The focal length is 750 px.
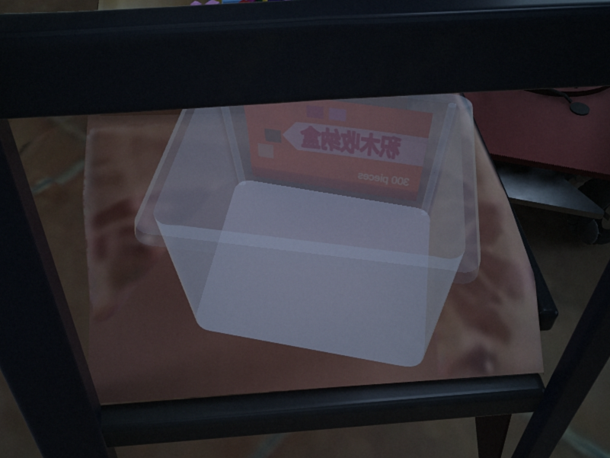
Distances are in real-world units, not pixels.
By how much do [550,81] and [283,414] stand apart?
11.00 inches

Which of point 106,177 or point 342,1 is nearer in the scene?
point 342,1

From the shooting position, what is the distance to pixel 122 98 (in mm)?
292

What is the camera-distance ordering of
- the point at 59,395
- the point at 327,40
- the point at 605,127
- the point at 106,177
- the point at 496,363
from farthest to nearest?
the point at 605,127 > the point at 106,177 > the point at 496,363 > the point at 59,395 > the point at 327,40

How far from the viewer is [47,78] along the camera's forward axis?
0.922 ft

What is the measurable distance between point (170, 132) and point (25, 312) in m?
0.322

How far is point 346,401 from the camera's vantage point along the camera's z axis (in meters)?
0.498

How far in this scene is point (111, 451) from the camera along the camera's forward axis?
0.509m

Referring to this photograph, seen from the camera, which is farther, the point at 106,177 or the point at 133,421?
the point at 106,177

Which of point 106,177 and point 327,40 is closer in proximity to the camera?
point 327,40

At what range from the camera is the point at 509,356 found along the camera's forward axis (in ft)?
1.716

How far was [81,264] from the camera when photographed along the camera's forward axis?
1163mm

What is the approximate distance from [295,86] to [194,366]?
0.861 feet

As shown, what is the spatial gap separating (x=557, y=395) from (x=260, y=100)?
313mm

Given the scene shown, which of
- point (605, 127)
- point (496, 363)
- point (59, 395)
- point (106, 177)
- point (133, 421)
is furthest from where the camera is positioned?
point (605, 127)

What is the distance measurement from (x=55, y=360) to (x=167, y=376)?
10.6cm

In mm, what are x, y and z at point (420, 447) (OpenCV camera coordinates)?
(151, 285, 983)

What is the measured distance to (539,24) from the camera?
0.291 metres

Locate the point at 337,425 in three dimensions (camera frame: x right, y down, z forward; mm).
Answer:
(22, 132, 508)

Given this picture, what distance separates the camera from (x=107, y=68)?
11.07 inches

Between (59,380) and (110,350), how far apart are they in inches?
3.60

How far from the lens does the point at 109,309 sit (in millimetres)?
531

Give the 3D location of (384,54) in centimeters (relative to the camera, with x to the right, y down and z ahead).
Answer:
(3.1, -6.7, 29.3)
